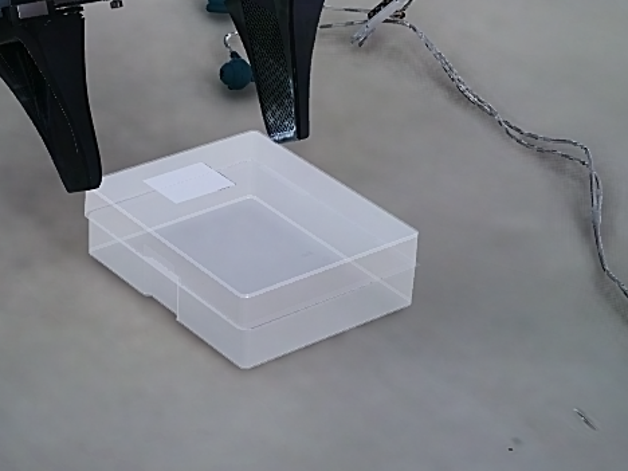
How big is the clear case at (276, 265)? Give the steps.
Real span ≈ 12.1 cm
Edges: (122, 169), (366, 322)
Span in the image = √((366 - 122)² + (322 - 169)²) = 288 px
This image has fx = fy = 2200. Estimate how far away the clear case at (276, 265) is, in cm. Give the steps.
Distance = focal length × real span / span in the image = 2200 × 12.1 / 288 = 92.4 cm
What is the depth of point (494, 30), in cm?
114.1
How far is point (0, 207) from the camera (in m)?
0.951
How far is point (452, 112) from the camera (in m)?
1.053
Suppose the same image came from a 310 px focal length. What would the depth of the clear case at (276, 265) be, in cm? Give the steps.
Distance = focal length × real span / span in the image = 310 × 12.1 / 288 = 13.0 cm
